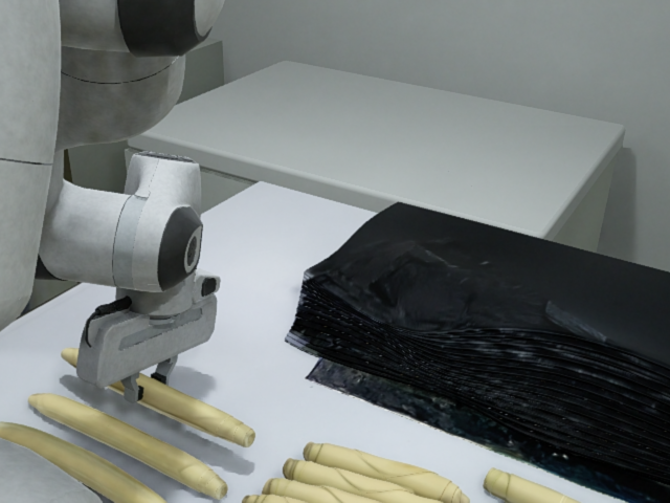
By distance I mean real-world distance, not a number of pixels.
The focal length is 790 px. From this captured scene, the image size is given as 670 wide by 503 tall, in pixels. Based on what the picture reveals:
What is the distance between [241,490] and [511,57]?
1.576 metres

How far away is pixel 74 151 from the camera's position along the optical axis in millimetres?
2161

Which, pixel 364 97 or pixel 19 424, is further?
pixel 364 97

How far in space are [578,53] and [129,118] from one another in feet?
5.474

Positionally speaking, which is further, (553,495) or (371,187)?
(371,187)

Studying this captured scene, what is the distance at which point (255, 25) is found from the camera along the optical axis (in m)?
2.499

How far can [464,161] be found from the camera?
1712 millimetres

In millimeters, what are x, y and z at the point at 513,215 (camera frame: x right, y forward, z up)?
(336, 1490, 68)

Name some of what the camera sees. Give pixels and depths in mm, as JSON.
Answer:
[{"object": "black plastic sheet", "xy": [407, 395], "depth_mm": 1035}, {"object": "pale dough roll", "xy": [385, 489], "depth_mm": 817}]

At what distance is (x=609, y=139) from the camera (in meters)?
1.850

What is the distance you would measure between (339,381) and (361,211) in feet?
1.711

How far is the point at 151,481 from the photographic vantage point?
897mm

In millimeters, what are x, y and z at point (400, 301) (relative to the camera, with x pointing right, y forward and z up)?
(92, 1108, -70)

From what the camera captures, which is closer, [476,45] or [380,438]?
[380,438]

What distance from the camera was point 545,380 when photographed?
0.975 meters

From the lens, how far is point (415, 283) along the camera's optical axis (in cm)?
114.1

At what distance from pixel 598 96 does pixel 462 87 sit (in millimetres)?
376

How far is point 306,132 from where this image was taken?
184.4cm
